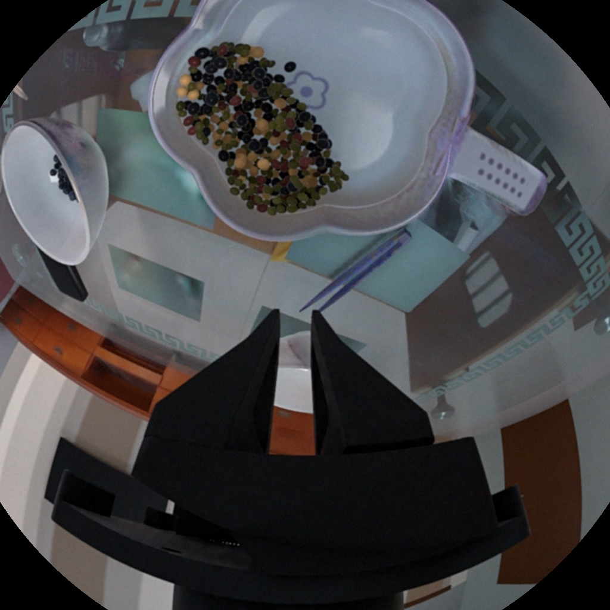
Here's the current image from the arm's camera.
**Question:** What distance is the purple tweezers seen at <350, 272> from the camera at?
**Answer:** about 0.176 m

**Question:** By what amount is the white bowl seen at <55, 218> deeper than pixel <430, 103>?
**Answer:** about 0.049 m

**Question:** Of the two, pixel <382, 143> and pixel <454, 164>, which one is farther back?
**Answer:** pixel <382, 143>

**Question:** please estimate depth for pixel <293, 164>
**Answer:** about 0.116 m

**Question:** Please tell me the depth of the mixed beans seen at <304, 118> as seen from the camera.
**Answer:** about 0.096 m

**Question:** I'm checking: pixel <357, 137> further than 0.05 m from the camera? (Y/N)
**Answer:** Y

**Question:** How far is pixel <331, 89> beyond pixel <374, 545> as seen from the camera?
**Answer:** about 0.065 m

